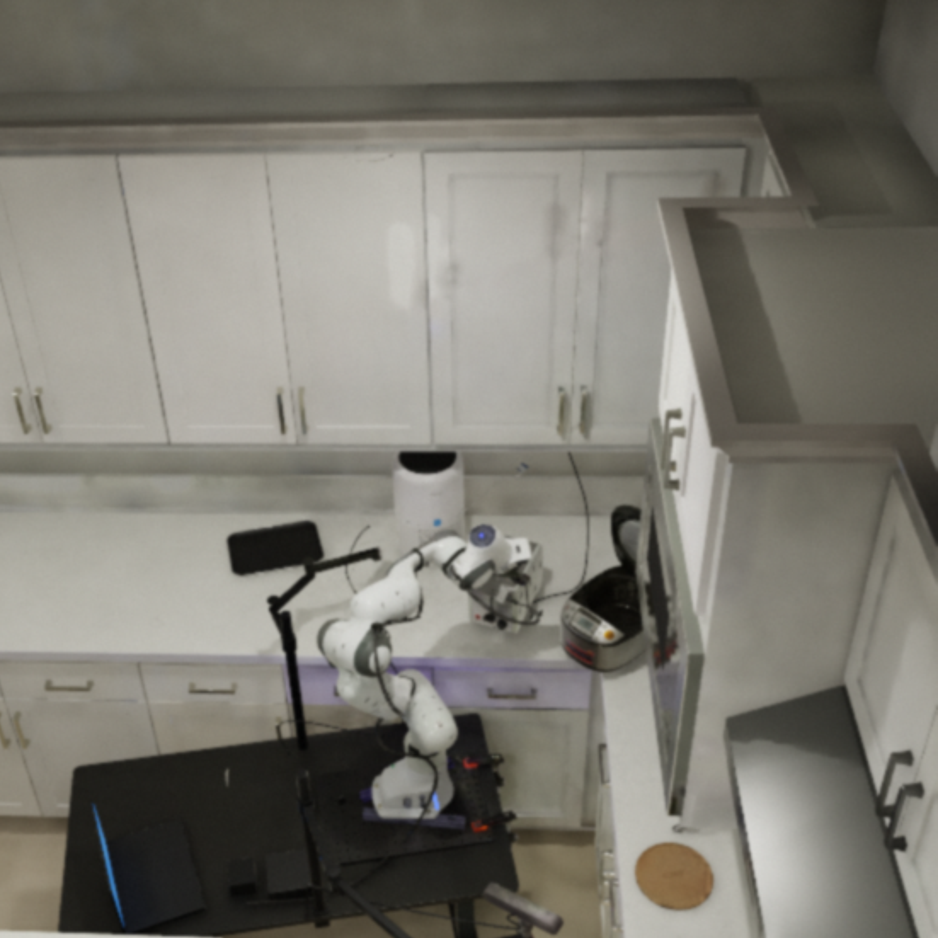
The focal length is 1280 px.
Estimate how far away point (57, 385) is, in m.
3.669
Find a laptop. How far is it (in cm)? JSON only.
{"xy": [154, 875], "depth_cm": 341.3}
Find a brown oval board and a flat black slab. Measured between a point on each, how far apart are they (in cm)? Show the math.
Brown oval board: at (661, 863), depth ≈ 314.9 cm
Flat black slab: at (273, 549), depth ≈ 416.7 cm
Gap in the image plane ≈ 125.9 cm
Depth gap = 416.7 − 314.9 = 101.8 cm
Distance = √(gap in the image plane² + depth gap²) = √(125.9² + 101.8²) = 161.9 cm
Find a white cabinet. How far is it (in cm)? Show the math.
Location: (491, 387)
Edges: (429, 296), (575, 296)
Size in pixels = 575 − 429 = 146 px
Real size ≈ 38.5 cm
Depth = focal length × real size ÷ size in pixels = 1280 × 38.5 ÷ 146 = 337.5 cm
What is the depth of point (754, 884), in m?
2.154
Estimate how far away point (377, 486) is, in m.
4.213
